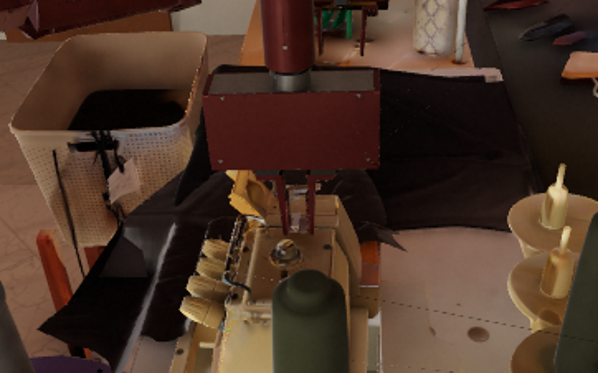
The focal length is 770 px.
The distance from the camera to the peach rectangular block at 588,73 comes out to 5 ft.
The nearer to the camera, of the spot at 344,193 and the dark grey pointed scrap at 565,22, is the spot at 344,193.
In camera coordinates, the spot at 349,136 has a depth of 2 ft.
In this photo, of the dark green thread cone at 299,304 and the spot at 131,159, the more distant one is the spot at 131,159.
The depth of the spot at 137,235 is 4 ft.
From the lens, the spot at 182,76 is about 6 ft away.
